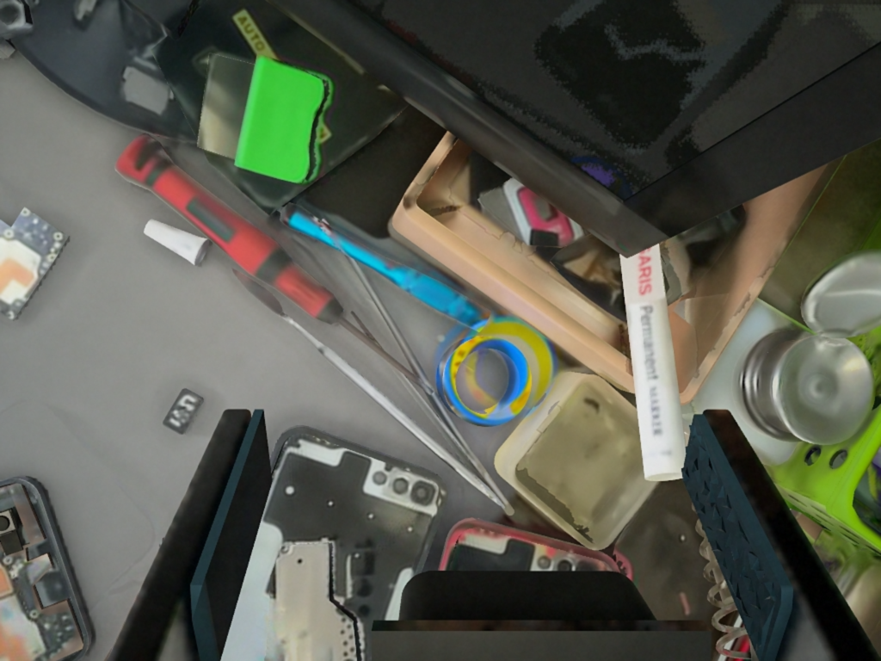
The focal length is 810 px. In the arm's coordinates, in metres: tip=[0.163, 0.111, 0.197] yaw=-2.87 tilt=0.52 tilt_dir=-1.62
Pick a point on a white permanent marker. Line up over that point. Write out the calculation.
White permanent marker: pixel (656, 319)
Where the gripper would land: (397, 395)
Gap right in the picture ≈ 0.083 m
Gap up in the picture ≈ 0.030 m
Picture right, in the arm's axes = (cos(yaw), sin(yaw)) = (cos(-2.87), sin(-2.87)) = (-0.963, -0.268)
Picture up, in the arm's axes = (-sin(yaw), cos(yaw)) = (0.268, -0.963)
Move = gap right · picture right + gap up · picture up = 0.083 · (-0.963, -0.268) + 0.030 · (0.268, -0.963) = (-0.072, -0.051) m
Goal = tip + move = (0.163, 0.111) + (-0.072, -0.051) = (0.091, 0.060) m
Length of the move = √((-0.072)² + (-0.051)²) = 0.088 m
Lined up to begin with (within 0.02 m)? 0.088 ≥ 0.02, so no
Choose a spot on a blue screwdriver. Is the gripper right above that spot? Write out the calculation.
Blue screwdriver: pixel (402, 277)
Where the gripper would land: (397, 395)
Gap right in the picture ≈ 0.001 m
Gap up in the picture ≈ 0.047 m
Picture right, in the arm's axes = (cos(yaw), sin(yaw)) = (cos(-2.87), sin(-2.87)) = (-0.963, -0.268)
Picture up, in the arm's axes = (-sin(yaw), cos(yaw)) = (0.268, -0.963)
Move = gap right · picture right + gap up · picture up = 0.001 · (-0.963, -0.268) + 0.047 · (0.268, -0.963) = (0.012, -0.046) m
Goal = tip + move = (0.163, 0.111) + (0.012, -0.046) = (0.175, 0.065) m
Length of the move = √(0.012² + (-0.046)²) = 0.048 m
Lined up (within 0.02 m)? 0.048 ≥ 0.02, so no
